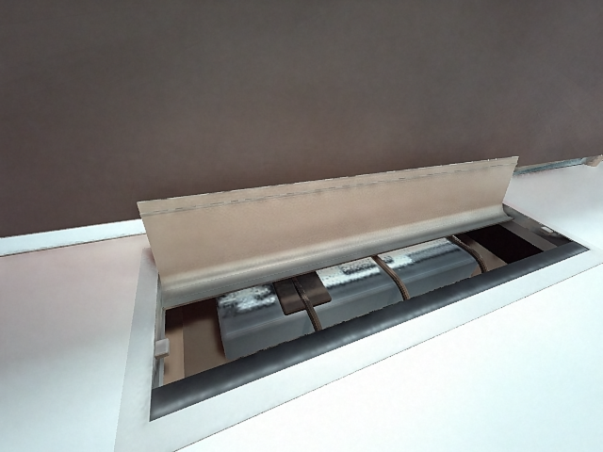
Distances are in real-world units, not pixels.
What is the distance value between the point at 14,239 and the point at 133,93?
159 millimetres

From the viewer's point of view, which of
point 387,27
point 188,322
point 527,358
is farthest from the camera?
point 188,322

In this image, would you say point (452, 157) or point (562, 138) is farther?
point (562, 138)

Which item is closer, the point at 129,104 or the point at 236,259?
the point at 129,104

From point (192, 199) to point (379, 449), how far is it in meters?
0.163

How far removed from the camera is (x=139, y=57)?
0.445 feet

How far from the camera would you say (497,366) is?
13.9 cm

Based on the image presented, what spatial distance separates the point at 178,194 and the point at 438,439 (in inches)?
8.33

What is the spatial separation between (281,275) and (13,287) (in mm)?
171

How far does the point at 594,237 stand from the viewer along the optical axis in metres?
0.253

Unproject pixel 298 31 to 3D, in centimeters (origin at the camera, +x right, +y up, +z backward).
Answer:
(-0.2, 12.3, -15.6)

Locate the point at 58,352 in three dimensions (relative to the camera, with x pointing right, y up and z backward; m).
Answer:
(-0.126, -0.066, -0.128)

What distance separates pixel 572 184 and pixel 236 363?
511 millimetres

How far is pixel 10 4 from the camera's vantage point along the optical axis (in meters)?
0.110

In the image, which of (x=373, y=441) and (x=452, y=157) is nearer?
(x=373, y=441)

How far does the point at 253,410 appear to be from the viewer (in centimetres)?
11.4

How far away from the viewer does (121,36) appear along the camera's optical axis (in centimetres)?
12.8

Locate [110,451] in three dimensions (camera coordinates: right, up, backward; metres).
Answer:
(-0.077, -0.092, -0.100)

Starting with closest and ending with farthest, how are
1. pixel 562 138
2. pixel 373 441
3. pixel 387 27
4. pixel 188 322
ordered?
1. pixel 373 441
2. pixel 387 27
3. pixel 188 322
4. pixel 562 138

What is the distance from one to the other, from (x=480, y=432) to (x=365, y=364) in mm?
56

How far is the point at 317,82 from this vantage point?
17.8 cm

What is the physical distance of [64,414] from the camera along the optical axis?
4.27 inches

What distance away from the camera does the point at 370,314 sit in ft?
0.528
